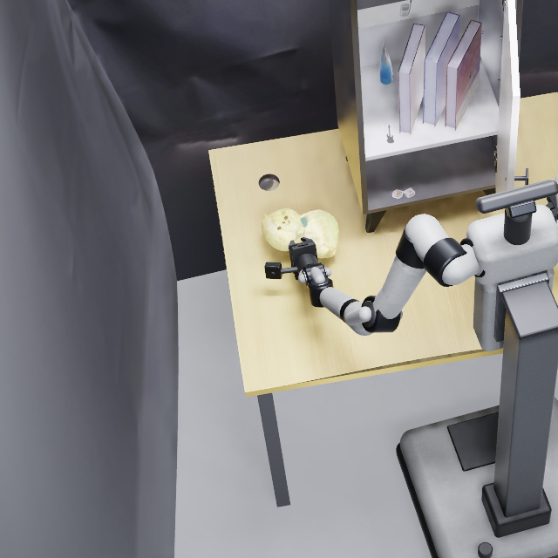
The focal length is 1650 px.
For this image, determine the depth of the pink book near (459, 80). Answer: 4.0 m
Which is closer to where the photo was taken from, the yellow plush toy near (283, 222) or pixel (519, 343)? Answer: pixel (519, 343)
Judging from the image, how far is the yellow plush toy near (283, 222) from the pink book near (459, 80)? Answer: 0.6 m
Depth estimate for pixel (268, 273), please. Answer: 4.3 m
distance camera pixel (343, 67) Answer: 4.0 m
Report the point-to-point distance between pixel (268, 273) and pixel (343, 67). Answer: 0.6 m
